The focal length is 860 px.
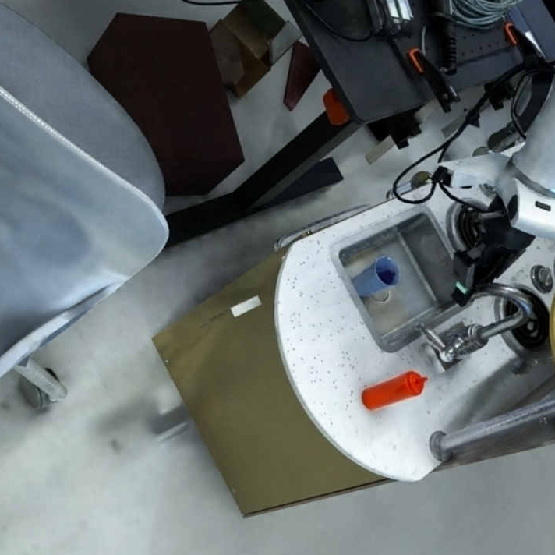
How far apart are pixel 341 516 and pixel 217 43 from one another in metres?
1.084

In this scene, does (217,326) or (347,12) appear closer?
(347,12)

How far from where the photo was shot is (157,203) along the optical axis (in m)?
1.281

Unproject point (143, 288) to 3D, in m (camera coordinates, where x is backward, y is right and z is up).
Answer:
(-1.744, -0.270, -0.023)

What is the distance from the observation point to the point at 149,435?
163.9cm

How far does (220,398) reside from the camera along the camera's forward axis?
1.602m

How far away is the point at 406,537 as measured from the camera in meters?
1.885

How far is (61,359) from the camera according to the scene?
1.596m

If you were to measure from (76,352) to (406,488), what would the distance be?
31.78 inches

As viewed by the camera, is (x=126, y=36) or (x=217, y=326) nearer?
(x=217, y=326)

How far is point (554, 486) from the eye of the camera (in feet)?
7.196

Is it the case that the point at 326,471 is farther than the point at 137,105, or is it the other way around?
the point at 137,105

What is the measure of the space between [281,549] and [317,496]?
0.914 feet

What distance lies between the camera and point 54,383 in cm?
144.9

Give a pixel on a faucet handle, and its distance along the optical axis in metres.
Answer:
(426, 333), 1.290 metres

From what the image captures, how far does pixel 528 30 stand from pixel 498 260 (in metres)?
0.583

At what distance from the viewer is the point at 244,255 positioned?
75.28 inches

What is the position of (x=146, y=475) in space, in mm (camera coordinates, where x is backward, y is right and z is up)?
(-1607, -245, -369)
